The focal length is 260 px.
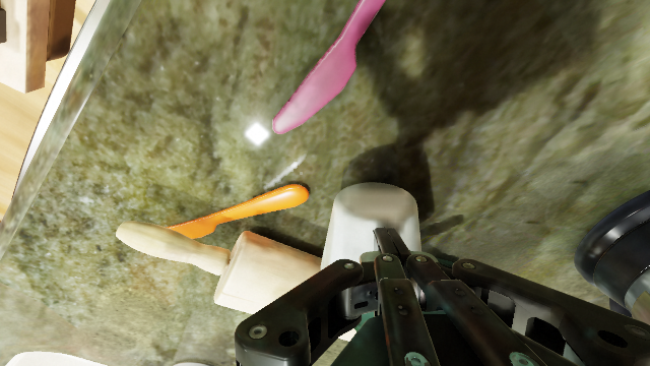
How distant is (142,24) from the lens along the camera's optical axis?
15.3cm

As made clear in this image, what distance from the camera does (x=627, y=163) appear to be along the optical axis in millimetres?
206

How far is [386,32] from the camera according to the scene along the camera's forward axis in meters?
0.15

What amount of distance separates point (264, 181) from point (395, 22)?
0.14 meters

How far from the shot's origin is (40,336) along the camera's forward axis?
0.38 m

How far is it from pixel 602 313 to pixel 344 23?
0.17 m

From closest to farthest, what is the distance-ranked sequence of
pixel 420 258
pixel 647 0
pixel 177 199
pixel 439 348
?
pixel 439 348
pixel 420 258
pixel 647 0
pixel 177 199

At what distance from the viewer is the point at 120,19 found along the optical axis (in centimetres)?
15.2

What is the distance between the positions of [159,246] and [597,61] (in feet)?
1.06

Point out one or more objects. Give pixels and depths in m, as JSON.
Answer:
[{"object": "pink knife", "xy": [313, 90], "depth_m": 0.171}, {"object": "rolling pin", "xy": [266, 259], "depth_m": 0.215}, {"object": "orange knife", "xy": [287, 193], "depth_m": 0.215}]

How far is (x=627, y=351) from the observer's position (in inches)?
2.75

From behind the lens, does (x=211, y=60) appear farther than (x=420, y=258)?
Yes

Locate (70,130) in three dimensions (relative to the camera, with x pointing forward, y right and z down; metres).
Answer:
(0.192, -0.185, -0.038)

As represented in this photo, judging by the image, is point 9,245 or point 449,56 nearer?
point 449,56

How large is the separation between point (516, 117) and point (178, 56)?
22.8cm

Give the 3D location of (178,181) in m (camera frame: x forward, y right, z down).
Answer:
(0.218, -0.121, -0.001)

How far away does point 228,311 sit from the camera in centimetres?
33.7

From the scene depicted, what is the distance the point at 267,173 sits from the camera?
0.21 meters
